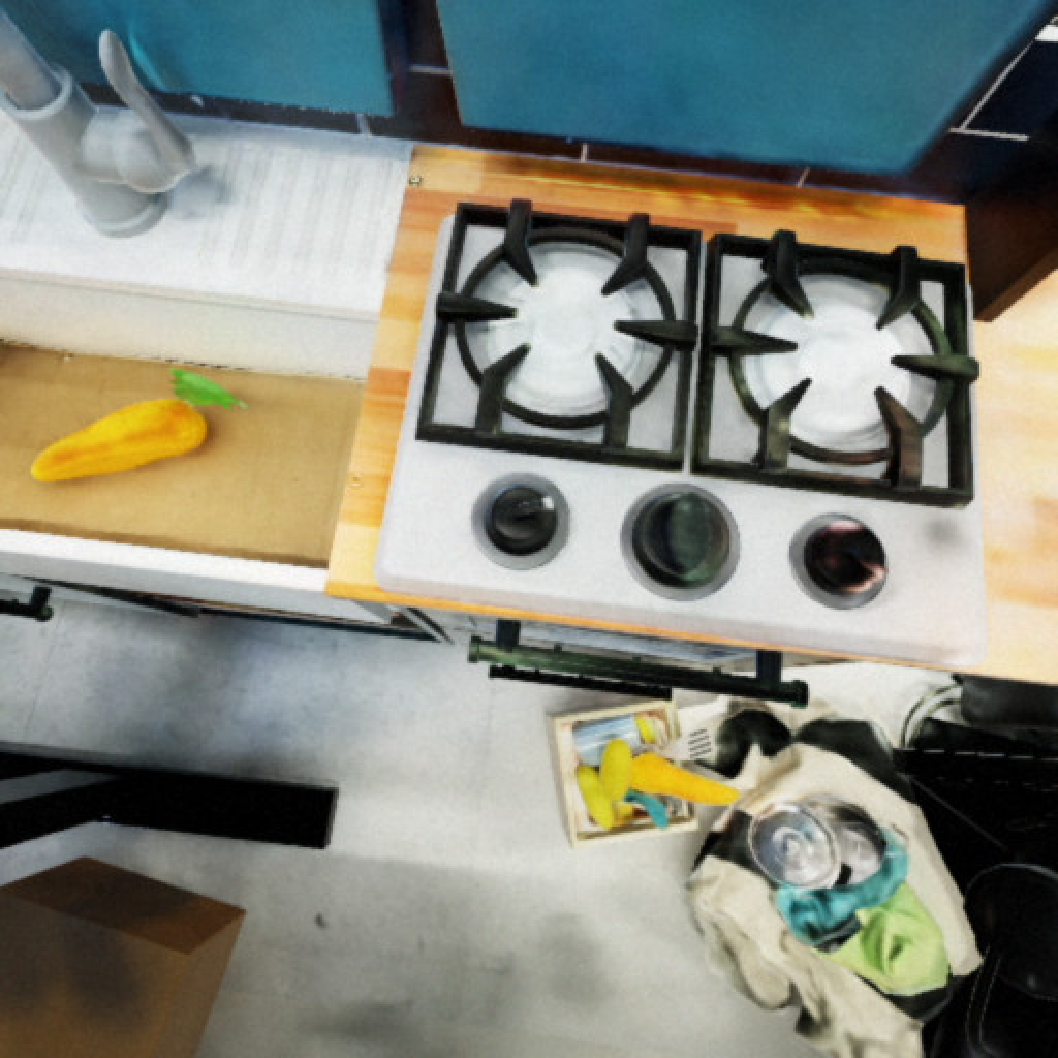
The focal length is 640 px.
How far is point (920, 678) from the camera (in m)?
0.86
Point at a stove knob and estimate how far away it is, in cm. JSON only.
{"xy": [852, 554], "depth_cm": 30.1}
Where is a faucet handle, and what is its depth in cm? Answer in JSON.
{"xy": [170, 135], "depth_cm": 31.7}
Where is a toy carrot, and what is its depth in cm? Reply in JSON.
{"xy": [133, 434], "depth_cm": 40.4}
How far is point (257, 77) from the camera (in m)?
0.32
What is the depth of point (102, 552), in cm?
34.1
